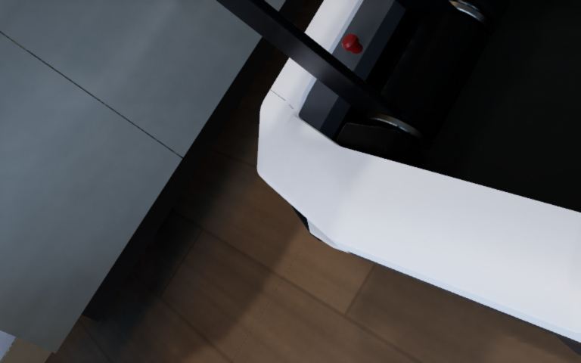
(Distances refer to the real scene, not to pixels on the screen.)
Straight-line distance, pixel [281, 231] to pixel [23, 156]: 46 centimetres.
Taking depth into account, pixel [259, 314] and pixel [120, 322] are 43 centimetres apart.
In the depth comparison of pixel [254, 10] and pixel [296, 330], the closer one is pixel [254, 10].
